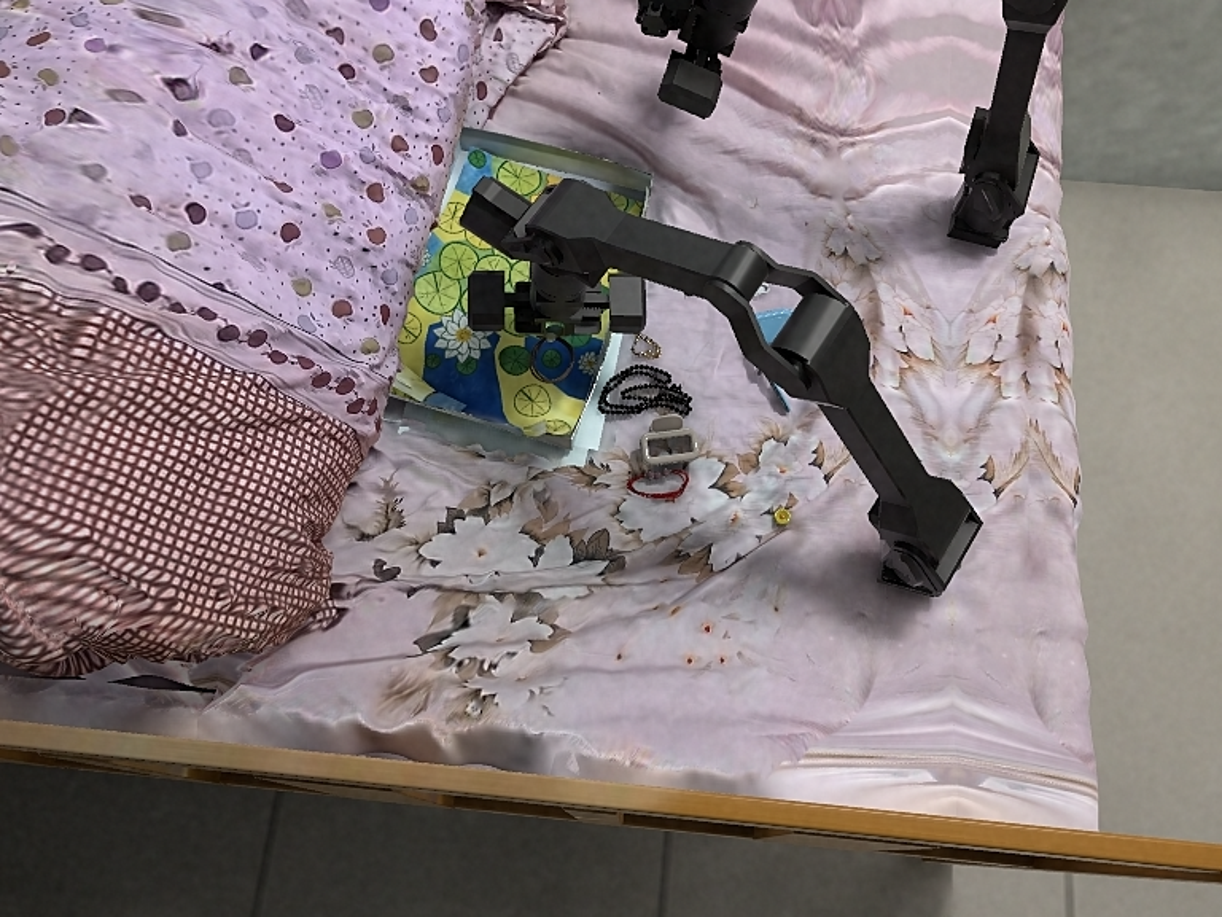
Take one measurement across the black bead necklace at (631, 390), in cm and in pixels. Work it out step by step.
Real span ≈ 8.8 cm
Endpoints: (603, 390), (680, 390)
Apparent span = 680 - 603 = 77 px
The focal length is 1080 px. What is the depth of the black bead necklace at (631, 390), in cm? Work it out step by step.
Depth = focal length · real span / apparent span = 1080 · 8.8 / 77 = 123.4 cm
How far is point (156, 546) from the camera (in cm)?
91.8
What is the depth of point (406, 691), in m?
1.099
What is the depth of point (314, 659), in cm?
112.2
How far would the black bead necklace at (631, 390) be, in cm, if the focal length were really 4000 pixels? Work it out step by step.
Depth = focal length · real span / apparent span = 4000 · 8.8 / 77 = 457.1 cm
